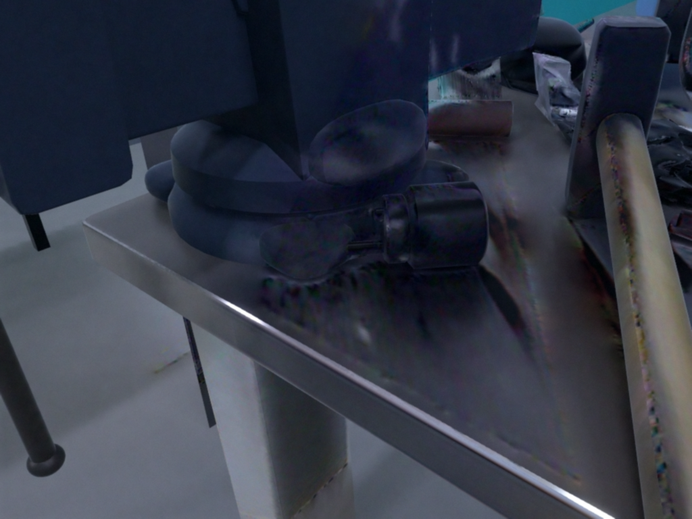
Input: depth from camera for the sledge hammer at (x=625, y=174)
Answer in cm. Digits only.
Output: 31.5
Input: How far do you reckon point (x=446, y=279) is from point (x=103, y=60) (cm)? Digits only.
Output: 21.7
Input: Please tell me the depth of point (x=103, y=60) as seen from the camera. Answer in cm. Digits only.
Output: 26.8
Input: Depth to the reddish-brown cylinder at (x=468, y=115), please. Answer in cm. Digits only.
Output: 53.3
